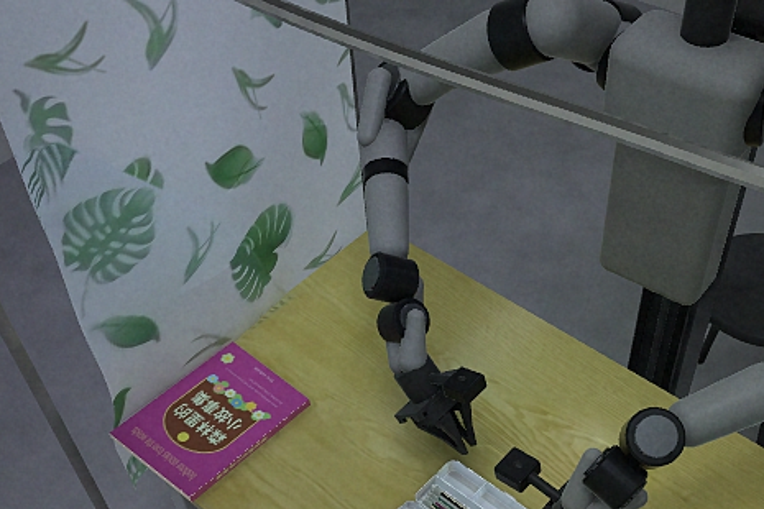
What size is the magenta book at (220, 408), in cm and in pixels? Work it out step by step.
Real size ≈ 23.9 cm
Opposite edges: (149, 468), (269, 369)
Apparent size = √((269 − 149)² + (468 − 369)²) = 156 px
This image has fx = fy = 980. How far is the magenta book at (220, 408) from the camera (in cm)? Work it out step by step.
Distance = focal length × real size / apparent size = 980 × 23.9 / 156 = 150.1 cm
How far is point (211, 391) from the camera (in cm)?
150.1
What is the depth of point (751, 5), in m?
1.247
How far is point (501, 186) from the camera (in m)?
2.953
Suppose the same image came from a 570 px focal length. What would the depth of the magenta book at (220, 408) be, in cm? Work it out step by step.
Distance = focal length × real size / apparent size = 570 × 23.9 / 156 = 87.3 cm
